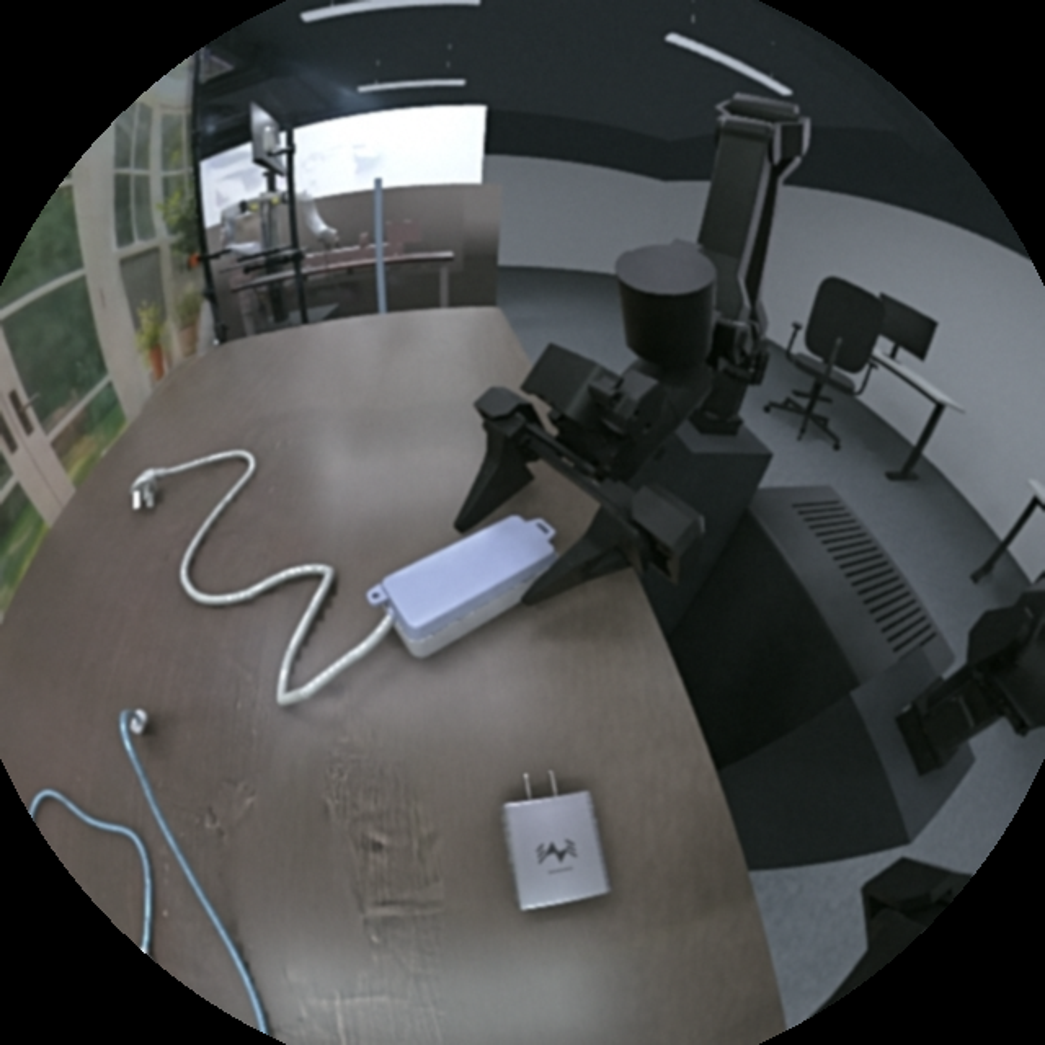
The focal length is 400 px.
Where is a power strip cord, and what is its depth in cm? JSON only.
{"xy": [288, 665], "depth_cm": 20.2}
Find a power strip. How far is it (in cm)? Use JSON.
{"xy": [440, 600], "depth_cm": 21.7}
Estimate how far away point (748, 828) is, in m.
0.29
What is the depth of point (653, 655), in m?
0.23
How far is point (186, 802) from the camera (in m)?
0.13
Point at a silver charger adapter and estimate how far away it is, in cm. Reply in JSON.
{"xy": [542, 862], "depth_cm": 12.4}
